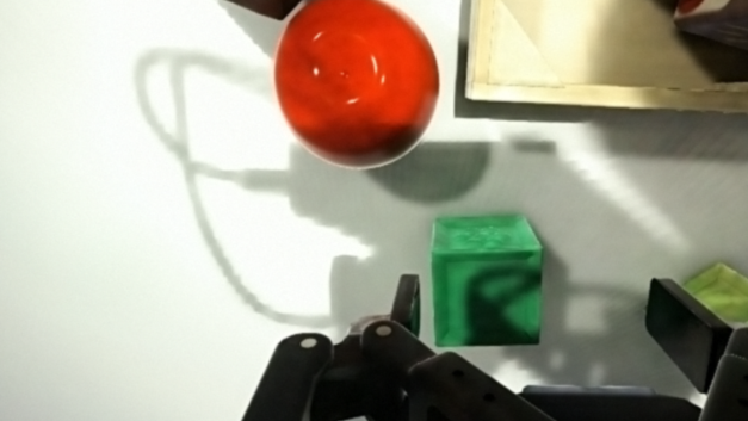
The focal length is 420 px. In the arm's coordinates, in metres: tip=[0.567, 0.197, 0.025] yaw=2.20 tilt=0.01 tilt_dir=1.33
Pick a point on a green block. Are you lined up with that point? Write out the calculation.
Green block: pixel (467, 309)
Going straight down, the gripper lands at: (512, 252)
Gap right in the picture ≈ -0.021 m
Gap up in the picture ≈ -0.033 m
Picture right, in the arm's axes = (cos(yaw), sin(yaw)) = (cos(2.20), sin(2.20)) = (-0.589, 0.808)
Picture up, in the arm's axes = (-sin(yaw), cos(yaw)) = (-0.808, -0.589)
Move = gap right × picture right + gap up × picture up = -0.021 × (-0.589, 0.808) + (-0.033) × (-0.808, -0.589) = (0.039, 0.002) m
New position = tip + move = (0.567, 0.197) + (0.039, 0.002) = (0.606, 0.199) m
Length of the move = √(0.039² + 0.002²) = 0.039 m
Lined up (within 0.02 m)? 0.039 ≥ 0.02, so no
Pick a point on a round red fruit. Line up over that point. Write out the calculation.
Round red fruit: pixel (371, 84)
Going straight down, the gripper lands at: (512, 252)
Gap right in the picture ≈ -0.063 m
Gap up in the picture ≈ 0.077 m
Picture right, in the arm's axes = (cos(yaw), sin(yaw)) = (cos(2.20), sin(2.20)) = (-0.589, 0.808)
Picture up, in the arm's axes = (-sin(yaw), cos(yaw)) = (-0.808, -0.589)
Move = gap right × picture right + gap up × picture up = -0.063 × (-0.589, 0.808) + 0.077 × (-0.808, -0.589) = (-0.025, -0.096) m
New position = tip + move = (0.567, 0.197) + (-0.025, -0.096) = (0.542, 0.101) m
Length of the move = √((-0.025)² + (-0.096)²) = 0.099 m
Lined up before moving (within 0.02 m)? 0.099 ≥ 0.02, so no
